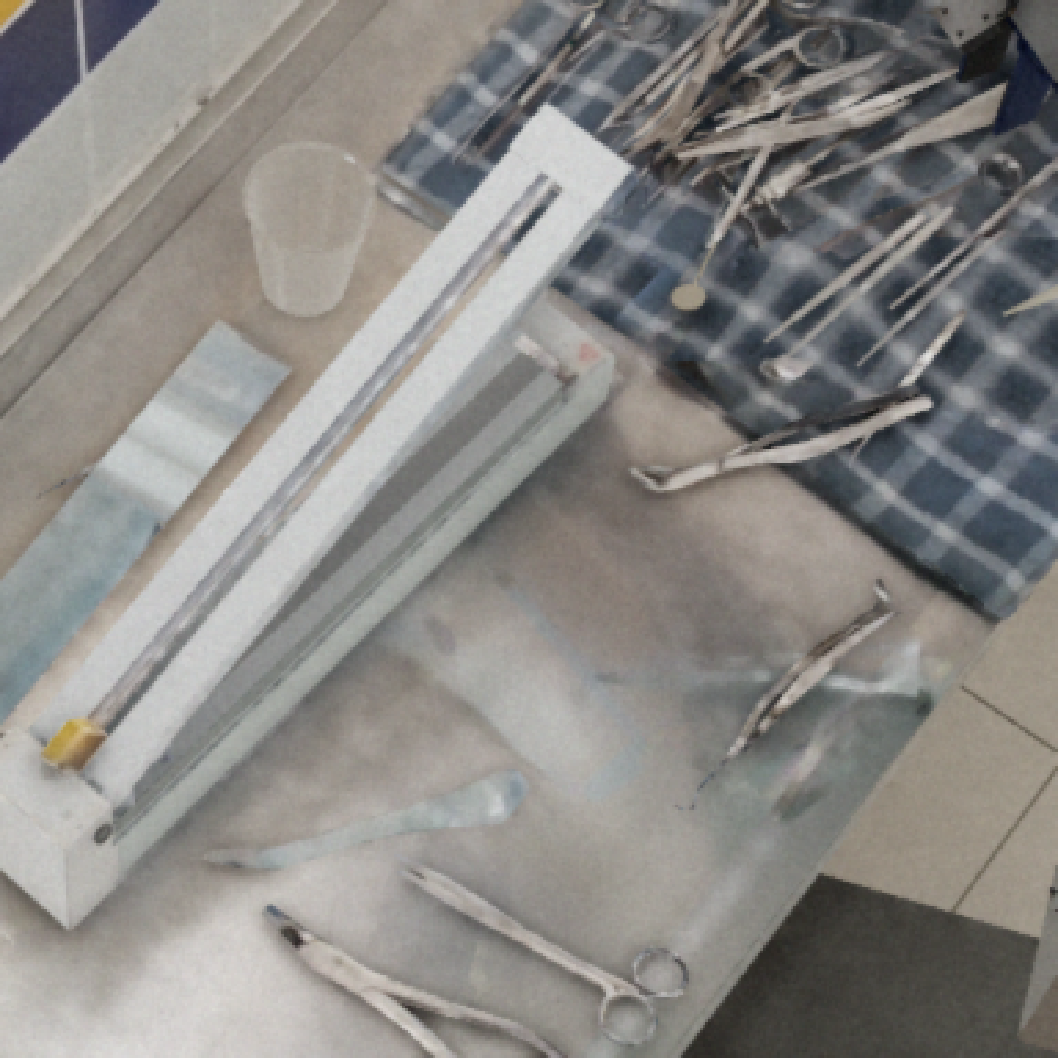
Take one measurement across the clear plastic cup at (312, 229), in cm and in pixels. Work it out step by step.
Physical size ~ 6.6 cm
Endpoints: (242, 203), (358, 247)
Apparent size = sqrt((358 - 242)**2 + (247 - 203)**2) = 124 px
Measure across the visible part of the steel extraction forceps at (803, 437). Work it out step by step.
Physical size ~ 16.4 cm
Endpoints: (644, 485), (930, 400)
Apparent size = sqrt((930 - 644)**2 + (485 - 400)**2) = 298 px
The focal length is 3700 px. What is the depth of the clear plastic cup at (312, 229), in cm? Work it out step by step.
Depth = focal length * physical size / apparent size = 3700 * 6.6 / 124 = 196.9 cm
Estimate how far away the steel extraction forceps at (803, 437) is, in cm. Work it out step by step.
Depth = focal length * physical size / apparent size = 3700 * 16.4 / 298 = 203.6 cm
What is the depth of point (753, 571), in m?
1.962
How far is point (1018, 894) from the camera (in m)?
2.847
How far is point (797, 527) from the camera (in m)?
1.975
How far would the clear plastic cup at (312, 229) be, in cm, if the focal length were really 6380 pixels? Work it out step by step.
Depth = focal length * physical size / apparent size = 6380 * 6.6 / 124 = 339.6 cm
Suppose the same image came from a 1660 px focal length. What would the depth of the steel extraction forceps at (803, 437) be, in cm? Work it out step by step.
Depth = focal length * physical size / apparent size = 1660 * 16.4 / 298 = 91.4 cm
